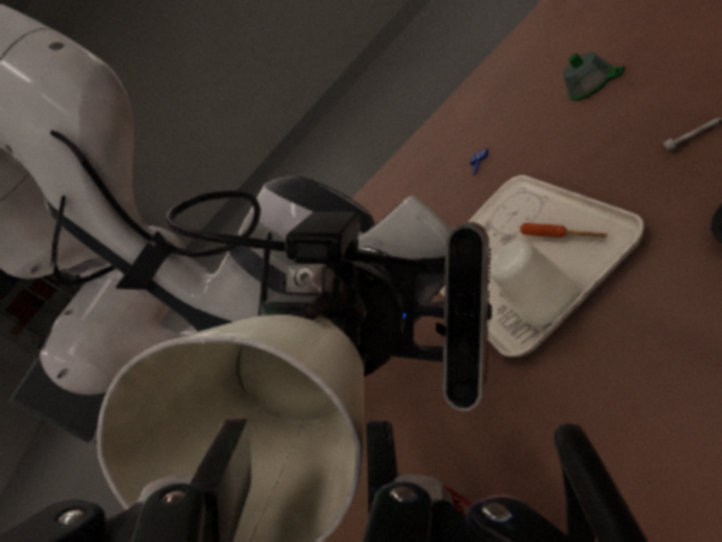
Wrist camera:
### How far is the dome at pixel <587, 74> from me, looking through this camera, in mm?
I'd estimate 852 mm.

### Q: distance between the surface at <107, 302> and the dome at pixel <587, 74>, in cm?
78.4 cm

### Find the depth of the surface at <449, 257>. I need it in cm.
The depth is 34.3 cm.

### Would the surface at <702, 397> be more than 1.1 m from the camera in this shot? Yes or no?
no

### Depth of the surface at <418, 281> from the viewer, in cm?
It's roughly 39.3 cm from the lens.

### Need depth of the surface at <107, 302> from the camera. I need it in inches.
Roughly 26.1 in from the viewpoint.

